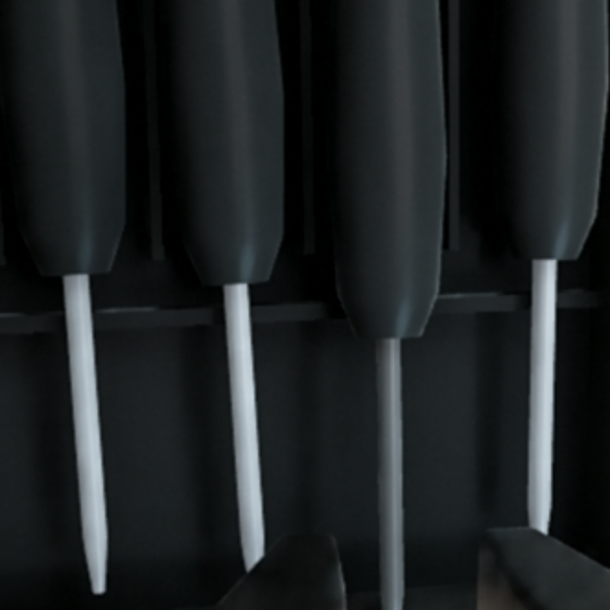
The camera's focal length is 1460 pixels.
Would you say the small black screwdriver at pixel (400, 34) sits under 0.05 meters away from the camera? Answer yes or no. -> no
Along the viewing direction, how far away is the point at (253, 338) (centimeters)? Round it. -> 14
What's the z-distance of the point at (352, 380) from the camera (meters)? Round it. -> 0.14
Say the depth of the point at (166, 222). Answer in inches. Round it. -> 5
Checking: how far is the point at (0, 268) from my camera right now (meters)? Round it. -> 0.13
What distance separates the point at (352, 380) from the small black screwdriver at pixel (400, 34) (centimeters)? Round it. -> 3
